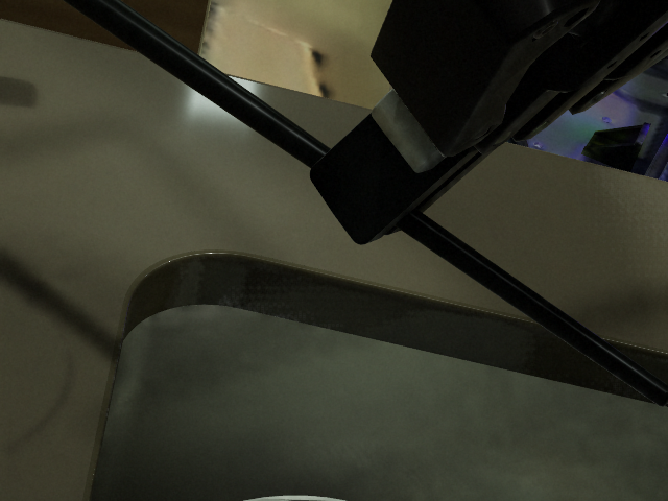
[request] Range to the black utensil at x=118, y=16? Round it.
[reply] 0.45 meters
[request] From where this photo was taken, how far away is point x=260, y=120? Round it.
[reply] 0.43 meters
[request] Check whether point x=432, y=109 lies at a greater depth than point x=423, y=350. (Y/N)
[reply] N
[request] Depth reading at point x=480, y=25? Round it.
[reply] 0.33 meters
